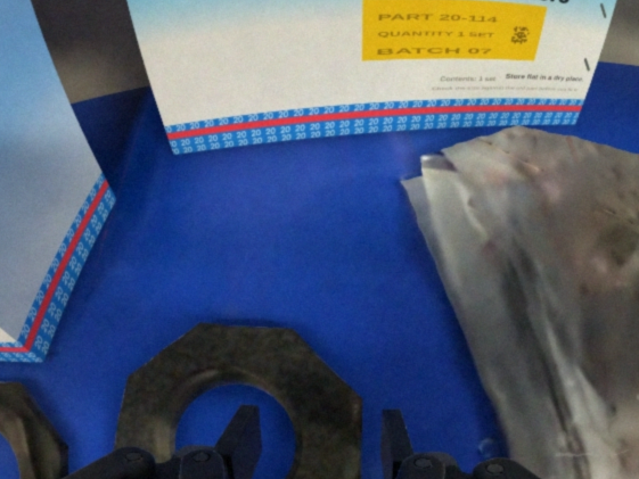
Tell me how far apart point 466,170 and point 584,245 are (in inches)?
3.50

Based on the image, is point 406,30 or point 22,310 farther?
point 406,30

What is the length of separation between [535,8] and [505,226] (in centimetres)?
15.2

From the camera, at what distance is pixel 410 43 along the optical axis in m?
0.232

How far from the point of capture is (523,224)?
200 mm

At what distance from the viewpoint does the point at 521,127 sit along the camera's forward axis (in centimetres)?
24.7

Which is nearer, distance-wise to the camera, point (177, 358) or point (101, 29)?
point (177, 358)

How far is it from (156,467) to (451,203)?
0.199 m

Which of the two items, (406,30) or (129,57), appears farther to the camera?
(129,57)

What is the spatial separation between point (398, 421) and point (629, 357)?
4.06 inches

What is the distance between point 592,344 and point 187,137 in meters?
0.277

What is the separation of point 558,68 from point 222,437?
31.0 cm

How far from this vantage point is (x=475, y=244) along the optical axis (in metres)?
0.203

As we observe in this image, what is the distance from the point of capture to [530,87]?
0.852 ft

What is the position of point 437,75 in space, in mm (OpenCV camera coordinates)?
(80, -111, 252)

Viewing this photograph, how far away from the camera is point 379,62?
0.242m

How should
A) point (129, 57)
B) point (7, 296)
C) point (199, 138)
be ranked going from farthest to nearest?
point (129, 57)
point (199, 138)
point (7, 296)

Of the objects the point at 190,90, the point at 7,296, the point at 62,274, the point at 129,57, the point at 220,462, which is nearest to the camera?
the point at 220,462

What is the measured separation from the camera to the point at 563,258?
0.586 ft

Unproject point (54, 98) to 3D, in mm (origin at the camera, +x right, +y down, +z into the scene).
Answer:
(-150, -76, 185)

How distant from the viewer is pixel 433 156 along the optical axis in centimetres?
25.2

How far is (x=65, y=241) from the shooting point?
8.33 inches

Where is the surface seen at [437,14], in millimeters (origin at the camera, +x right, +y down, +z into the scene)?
(72, -139, 216)
